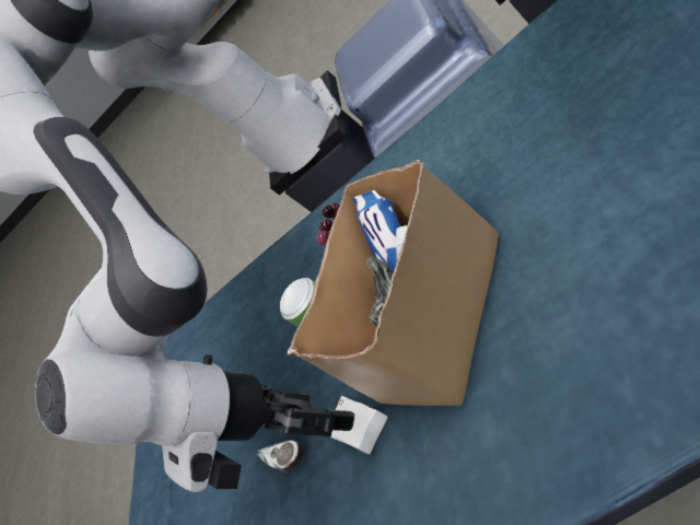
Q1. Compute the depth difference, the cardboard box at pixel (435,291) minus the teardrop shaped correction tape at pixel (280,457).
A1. -16.6 cm

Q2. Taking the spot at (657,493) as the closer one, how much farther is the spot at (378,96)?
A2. 67.8 cm

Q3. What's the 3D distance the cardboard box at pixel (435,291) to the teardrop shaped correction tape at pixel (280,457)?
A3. 33.5 cm

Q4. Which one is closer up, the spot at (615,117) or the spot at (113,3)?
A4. The spot at (615,117)

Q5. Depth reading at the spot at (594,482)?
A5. 73.9 cm

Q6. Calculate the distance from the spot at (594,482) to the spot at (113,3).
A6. 87.5 cm

